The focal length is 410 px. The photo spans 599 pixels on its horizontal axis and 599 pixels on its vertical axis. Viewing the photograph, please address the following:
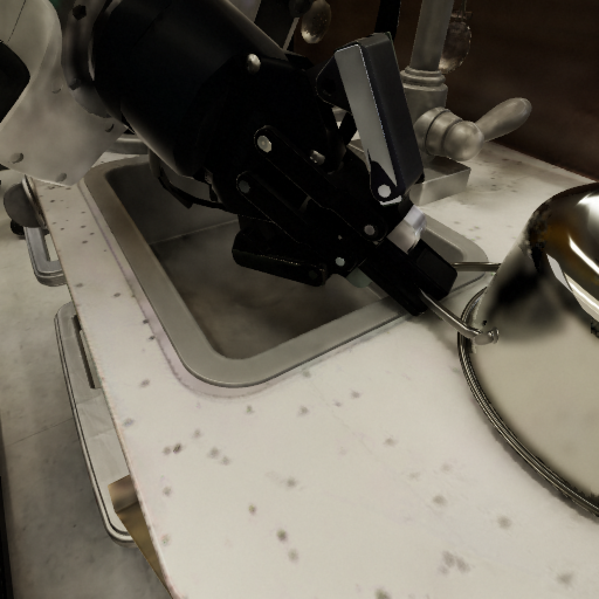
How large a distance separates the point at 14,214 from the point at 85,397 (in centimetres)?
19.1

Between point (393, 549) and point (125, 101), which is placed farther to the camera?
point (125, 101)

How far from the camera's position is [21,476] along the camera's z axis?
2.300 ft

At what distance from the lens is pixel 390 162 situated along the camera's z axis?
0.501ft

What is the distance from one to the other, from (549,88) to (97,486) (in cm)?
45.3

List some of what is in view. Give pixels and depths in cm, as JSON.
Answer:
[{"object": "faucet", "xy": [431, 28], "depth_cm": 25.5}, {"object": "tap lever", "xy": [449, 139], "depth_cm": 26.6}, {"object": "hanging ladle", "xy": [308, 19], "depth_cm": 46.9}]

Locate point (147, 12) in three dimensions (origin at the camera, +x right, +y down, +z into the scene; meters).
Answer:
(-0.058, -0.111, 0.156)

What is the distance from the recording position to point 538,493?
0.136 m

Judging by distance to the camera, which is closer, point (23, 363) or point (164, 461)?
point (164, 461)

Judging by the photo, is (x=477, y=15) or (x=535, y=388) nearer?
(x=535, y=388)

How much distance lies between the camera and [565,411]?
123mm

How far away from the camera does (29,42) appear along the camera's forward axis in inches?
6.26

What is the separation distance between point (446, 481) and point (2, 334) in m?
1.101

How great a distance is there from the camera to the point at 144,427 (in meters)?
0.150

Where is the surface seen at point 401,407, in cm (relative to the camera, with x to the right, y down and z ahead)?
(4.0, 4.3, 16.0)

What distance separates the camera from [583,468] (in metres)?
0.125

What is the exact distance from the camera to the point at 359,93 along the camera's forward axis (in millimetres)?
144

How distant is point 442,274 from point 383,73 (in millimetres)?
87
